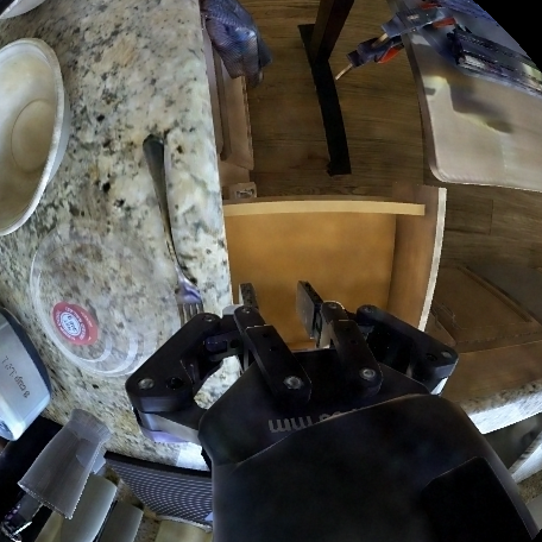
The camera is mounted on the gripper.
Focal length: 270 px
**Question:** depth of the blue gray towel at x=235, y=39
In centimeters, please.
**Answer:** 29.5 centimetres

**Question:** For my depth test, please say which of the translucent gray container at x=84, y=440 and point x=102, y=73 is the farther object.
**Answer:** the translucent gray container at x=84, y=440

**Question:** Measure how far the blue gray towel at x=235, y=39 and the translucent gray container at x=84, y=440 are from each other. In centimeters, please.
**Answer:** 66.7 centimetres

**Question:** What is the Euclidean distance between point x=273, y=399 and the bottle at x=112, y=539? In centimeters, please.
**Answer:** 73.7 centimetres

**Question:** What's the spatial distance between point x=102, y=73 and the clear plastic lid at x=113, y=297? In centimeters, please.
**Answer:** 22.4 centimetres

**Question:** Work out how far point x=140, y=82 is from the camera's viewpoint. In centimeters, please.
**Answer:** 17.6 centimetres

